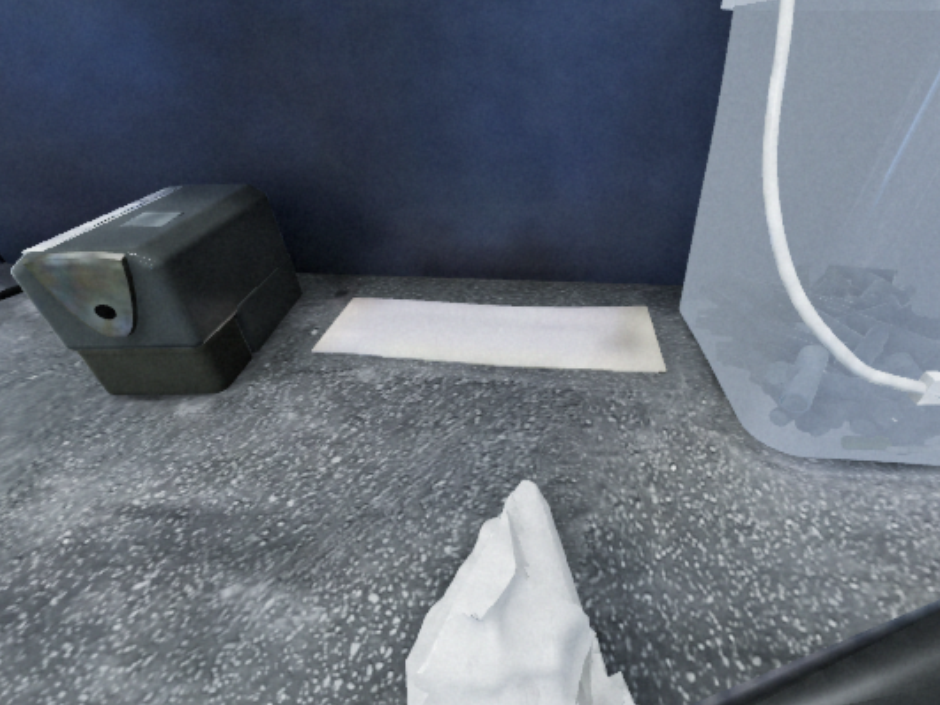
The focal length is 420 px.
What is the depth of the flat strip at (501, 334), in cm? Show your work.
Real size ≈ 26.9 cm
Edge pixels: (329, 328), (656, 340)
Size in pixels = √((656 − 329)² + (340 − 328)²) = 327 px
Distance from the camera = focal length × real size / size in pixels = 420 × 26.9 / 327 = 34.6 cm
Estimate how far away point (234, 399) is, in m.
0.282
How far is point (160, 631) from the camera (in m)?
0.170
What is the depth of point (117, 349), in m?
0.261
